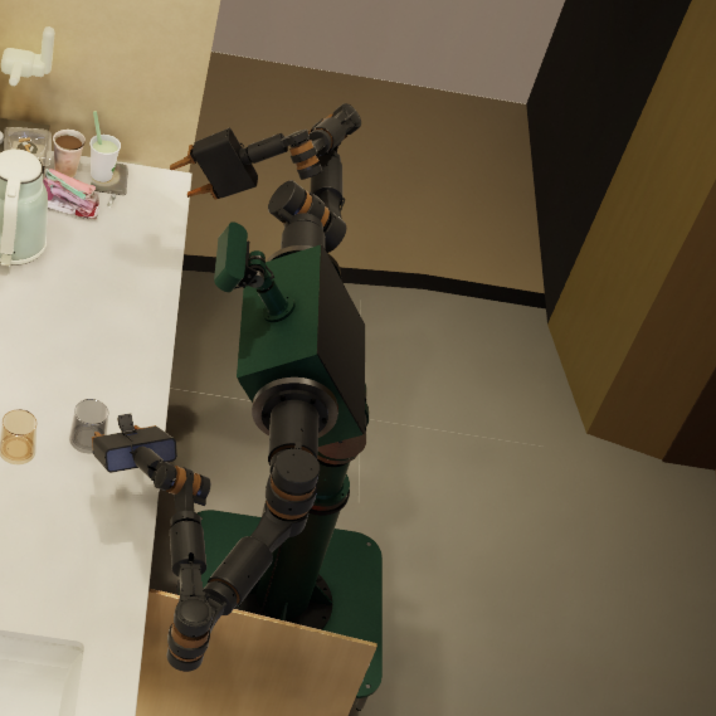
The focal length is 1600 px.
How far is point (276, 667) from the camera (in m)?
3.49
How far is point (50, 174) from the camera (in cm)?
371.2
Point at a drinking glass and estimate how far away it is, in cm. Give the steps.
Position in the image: (18, 442)
Edge pixels: (16, 464), (18, 409)
Span in the image = sqrt((18 - 16)^2 + (464 - 409)^2) = 55 px
Actual span ≈ 11.1 cm
Depth = focal length * actual span / span in the image = 1600 * 11.1 / 55 = 322.9 cm
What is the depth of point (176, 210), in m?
3.80
